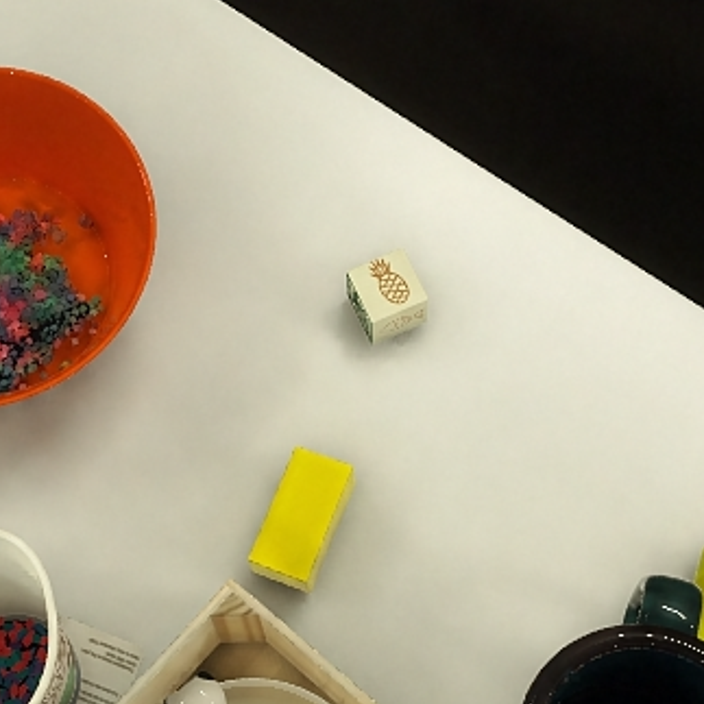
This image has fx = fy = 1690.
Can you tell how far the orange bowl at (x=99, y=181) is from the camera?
838 mm
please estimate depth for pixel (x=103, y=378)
834 mm
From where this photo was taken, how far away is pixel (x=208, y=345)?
839 mm
